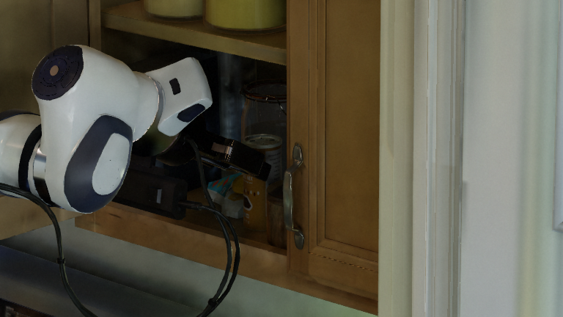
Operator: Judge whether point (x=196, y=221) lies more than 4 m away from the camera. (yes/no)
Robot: No.
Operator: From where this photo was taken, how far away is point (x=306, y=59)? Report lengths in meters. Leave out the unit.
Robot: 2.46
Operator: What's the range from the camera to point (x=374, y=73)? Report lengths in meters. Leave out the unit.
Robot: 2.41
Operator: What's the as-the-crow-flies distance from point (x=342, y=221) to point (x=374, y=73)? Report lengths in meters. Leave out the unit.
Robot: 0.19
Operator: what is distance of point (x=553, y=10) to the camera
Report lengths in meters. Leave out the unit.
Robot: 1.81
